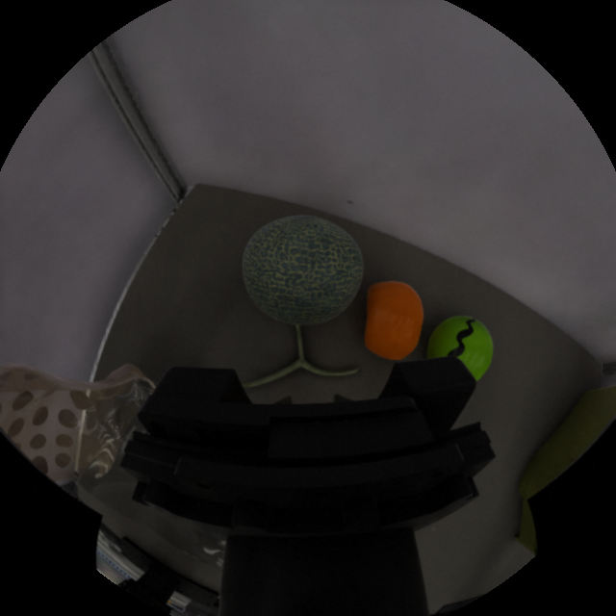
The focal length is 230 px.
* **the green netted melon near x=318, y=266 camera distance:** 0.181 metres.
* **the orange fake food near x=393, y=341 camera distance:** 0.220 metres.
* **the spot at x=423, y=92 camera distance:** 0.120 metres.
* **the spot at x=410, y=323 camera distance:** 0.212 metres.
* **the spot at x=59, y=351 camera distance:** 0.226 metres.
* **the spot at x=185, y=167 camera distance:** 0.332 metres.
